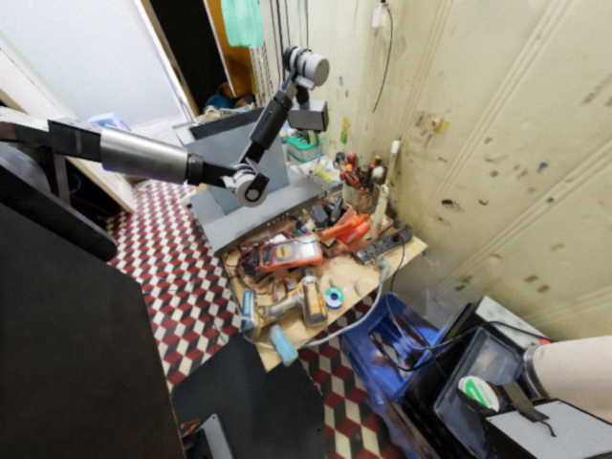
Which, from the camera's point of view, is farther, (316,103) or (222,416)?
(222,416)

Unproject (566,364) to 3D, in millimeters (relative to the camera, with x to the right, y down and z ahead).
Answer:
(534, 277, 369)

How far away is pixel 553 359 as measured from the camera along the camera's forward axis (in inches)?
15.50

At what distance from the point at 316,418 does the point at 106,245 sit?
0.797 metres

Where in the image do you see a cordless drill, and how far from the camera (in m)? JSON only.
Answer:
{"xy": [251, 315], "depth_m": 0.449}

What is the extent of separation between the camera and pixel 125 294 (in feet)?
0.766

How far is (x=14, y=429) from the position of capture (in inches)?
3.58

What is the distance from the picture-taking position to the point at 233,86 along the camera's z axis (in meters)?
1.277

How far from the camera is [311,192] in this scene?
789 mm

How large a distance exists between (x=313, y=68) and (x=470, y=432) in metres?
0.860

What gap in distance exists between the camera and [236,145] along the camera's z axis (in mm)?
620

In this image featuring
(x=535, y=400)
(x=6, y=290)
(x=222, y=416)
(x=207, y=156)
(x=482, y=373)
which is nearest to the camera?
(x=6, y=290)

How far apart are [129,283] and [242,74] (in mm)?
1535

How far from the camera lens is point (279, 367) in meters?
0.720

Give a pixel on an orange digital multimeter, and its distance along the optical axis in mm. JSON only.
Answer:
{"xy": [286, 257], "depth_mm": 541}

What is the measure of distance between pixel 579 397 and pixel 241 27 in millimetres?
1479

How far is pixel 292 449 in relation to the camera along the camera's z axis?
58.0 centimetres

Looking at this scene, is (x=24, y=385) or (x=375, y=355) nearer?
(x=24, y=385)

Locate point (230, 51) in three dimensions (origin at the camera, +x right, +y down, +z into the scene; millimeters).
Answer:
(-481, -1143, 1154)
